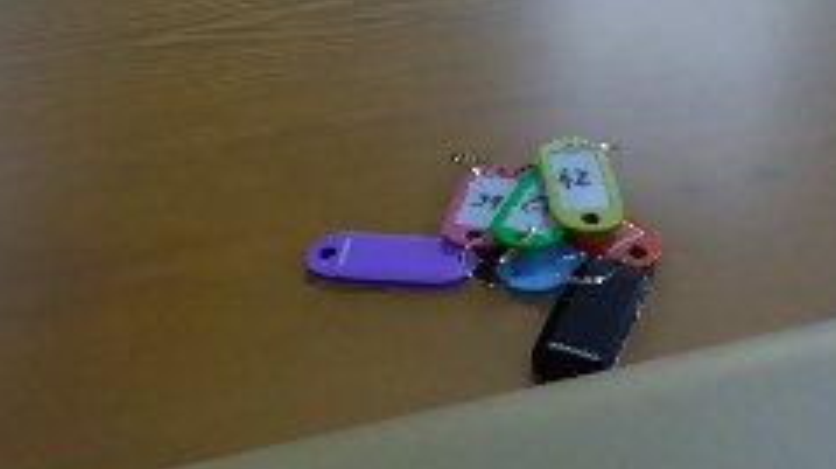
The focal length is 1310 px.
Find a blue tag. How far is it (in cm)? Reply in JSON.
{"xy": [543, 267], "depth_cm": 37.7}
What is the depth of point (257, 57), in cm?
49.4
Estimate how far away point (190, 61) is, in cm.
49.1
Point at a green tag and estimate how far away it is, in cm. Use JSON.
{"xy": [515, 236], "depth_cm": 38.0}
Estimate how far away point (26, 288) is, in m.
0.370
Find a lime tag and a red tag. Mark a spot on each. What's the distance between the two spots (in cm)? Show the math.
Lime tag: pixel (571, 187), depth ≈ 39.7 cm
Red tag: pixel (652, 246), depth ≈ 38.3 cm
Offset in the image plane ≈ 2.9 cm
Depth offset = 39.7 - 38.3 = 1.4 cm
Total distance = √(offset in the image plane² + depth offset²) = √(2.9² + 1.4²) = 3.2 cm
